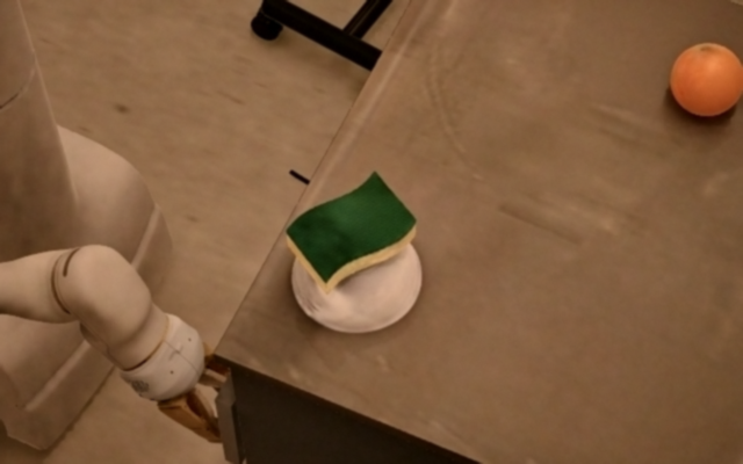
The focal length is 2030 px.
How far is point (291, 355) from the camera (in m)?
1.970
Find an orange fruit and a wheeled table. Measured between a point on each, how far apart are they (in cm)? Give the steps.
Orange fruit: at (719, 71), depth ~ 204.7 cm
Wheeled table: at (319, 33), depth ~ 311.3 cm
Offset across the image ~ 45.3 cm
Depth offset = 311.3 - 204.7 = 106.6 cm
Straight-line distance = sqrt(offset across the image**2 + depth offset**2) = sqrt(45.3**2 + 106.6**2) = 115.8 cm
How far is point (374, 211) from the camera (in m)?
1.937
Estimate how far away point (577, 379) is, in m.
1.950
